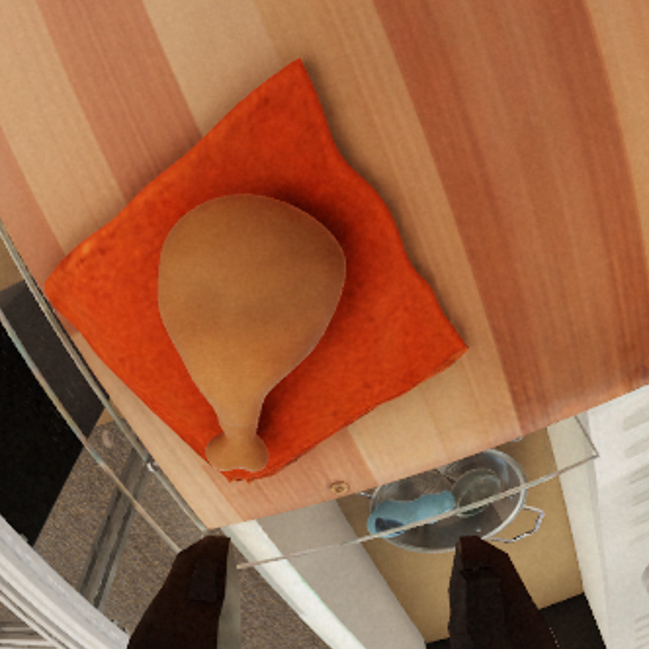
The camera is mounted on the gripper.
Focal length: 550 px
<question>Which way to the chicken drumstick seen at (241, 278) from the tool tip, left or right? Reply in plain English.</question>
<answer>I'd say left.</answer>
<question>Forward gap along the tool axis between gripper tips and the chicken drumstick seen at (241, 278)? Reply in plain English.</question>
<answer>Around 3 cm to go.</answer>
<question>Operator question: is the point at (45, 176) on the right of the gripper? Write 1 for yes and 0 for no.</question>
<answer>0</answer>
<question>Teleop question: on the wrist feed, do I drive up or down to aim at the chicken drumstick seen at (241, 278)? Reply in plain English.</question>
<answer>Shift up.</answer>
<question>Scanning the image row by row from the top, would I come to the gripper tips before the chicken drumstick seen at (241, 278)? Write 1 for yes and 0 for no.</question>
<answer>0.</answer>
